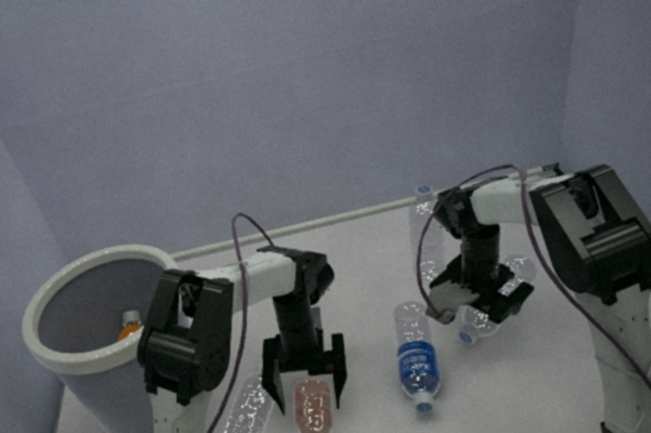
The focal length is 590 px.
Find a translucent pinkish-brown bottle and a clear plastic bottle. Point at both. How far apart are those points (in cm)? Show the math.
Translucent pinkish-brown bottle: pixel (314, 421), depth ≈ 93.1 cm
Clear plastic bottle: pixel (426, 371), depth ≈ 95.3 cm
Difference across the image ≈ 19.5 cm
Depth difference = 95.3 − 93.1 = 2.2 cm
Distance = √(difference across the image² + depth difference²) = √(19.5² + 2.2²) = 19.6 cm
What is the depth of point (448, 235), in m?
1.29
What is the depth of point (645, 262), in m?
0.65
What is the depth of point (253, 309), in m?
1.24
